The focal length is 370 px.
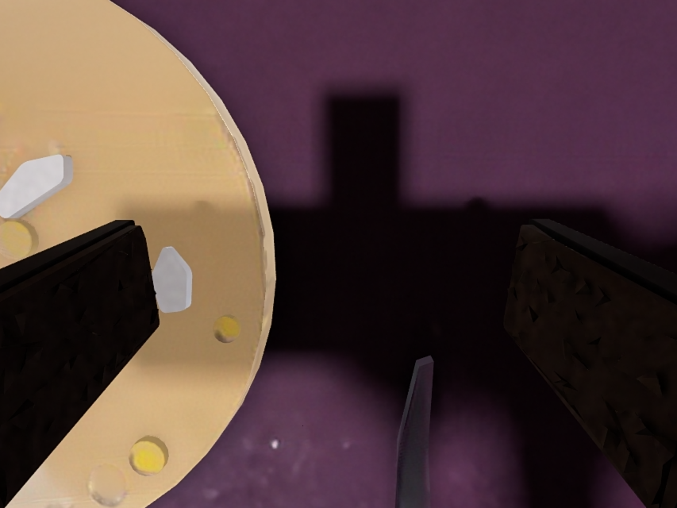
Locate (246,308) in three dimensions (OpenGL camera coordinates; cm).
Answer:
(-3.1, -1.8, -12.2)

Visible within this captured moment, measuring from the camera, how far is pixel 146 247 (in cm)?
8.0

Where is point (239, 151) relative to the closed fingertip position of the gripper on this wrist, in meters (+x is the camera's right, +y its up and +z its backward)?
(-0.030, 0.038, -0.035)

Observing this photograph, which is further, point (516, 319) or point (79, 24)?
point (79, 24)

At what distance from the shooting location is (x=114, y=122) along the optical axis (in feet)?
0.386

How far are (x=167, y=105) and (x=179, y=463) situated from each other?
122 mm

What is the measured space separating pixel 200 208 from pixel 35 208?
5.7 centimetres

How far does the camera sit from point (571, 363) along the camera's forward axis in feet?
0.203

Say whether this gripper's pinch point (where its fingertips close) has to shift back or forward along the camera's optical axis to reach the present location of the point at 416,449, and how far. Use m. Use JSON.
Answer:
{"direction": "forward", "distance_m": 0.046}

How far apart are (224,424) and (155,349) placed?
3.5cm

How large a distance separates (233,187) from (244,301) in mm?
37

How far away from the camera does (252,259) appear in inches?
4.72

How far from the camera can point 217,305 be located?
0.400 feet

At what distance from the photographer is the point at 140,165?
0.389 ft

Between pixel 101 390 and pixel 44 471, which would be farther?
pixel 44 471

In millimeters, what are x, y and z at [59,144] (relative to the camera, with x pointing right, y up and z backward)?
(-92, 36, -119)

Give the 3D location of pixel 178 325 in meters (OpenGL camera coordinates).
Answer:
(-0.054, -0.024, -0.123)

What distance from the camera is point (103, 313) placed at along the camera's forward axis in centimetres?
6.4

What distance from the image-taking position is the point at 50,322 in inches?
2.05

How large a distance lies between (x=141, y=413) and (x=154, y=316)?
6.7 centimetres

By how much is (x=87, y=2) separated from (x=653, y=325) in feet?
0.532

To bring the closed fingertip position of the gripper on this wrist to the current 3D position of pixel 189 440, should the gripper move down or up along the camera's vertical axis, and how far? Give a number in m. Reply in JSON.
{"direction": "down", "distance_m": 0.060}

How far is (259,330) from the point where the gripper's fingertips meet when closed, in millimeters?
51

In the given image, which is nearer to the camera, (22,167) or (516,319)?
(516,319)

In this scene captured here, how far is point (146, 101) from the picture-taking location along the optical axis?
117mm
